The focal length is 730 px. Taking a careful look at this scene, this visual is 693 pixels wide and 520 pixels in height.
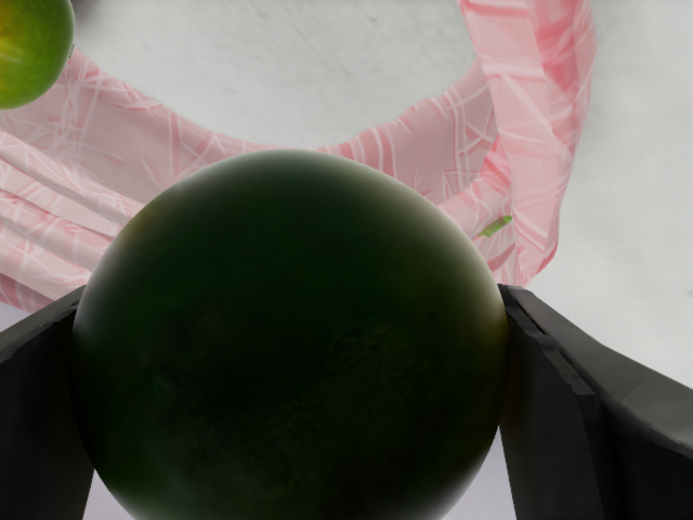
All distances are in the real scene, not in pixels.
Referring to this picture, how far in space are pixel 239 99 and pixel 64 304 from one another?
0.225 metres

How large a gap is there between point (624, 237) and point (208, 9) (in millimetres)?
234

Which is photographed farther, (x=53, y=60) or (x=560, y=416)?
(x=53, y=60)

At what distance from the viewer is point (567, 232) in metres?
0.385

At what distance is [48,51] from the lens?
0.264m

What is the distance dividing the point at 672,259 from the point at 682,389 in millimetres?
328

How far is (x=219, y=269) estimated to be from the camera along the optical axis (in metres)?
0.098

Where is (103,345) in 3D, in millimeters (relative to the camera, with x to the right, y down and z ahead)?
(-34, 12, 103)

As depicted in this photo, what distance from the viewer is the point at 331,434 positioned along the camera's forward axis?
0.316 ft

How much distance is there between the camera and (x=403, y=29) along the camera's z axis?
11.06 inches

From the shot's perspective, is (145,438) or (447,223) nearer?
(145,438)

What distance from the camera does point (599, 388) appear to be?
9.1cm

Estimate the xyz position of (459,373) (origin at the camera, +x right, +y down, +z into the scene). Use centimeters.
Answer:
(1.6, 1.6, 10.6)

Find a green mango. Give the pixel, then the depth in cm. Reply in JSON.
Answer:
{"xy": [267, 374], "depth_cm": 9.5}

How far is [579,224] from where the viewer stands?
37.7 centimetres

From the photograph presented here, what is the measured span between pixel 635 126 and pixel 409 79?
95 millimetres

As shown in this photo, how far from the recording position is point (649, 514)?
0.077 metres
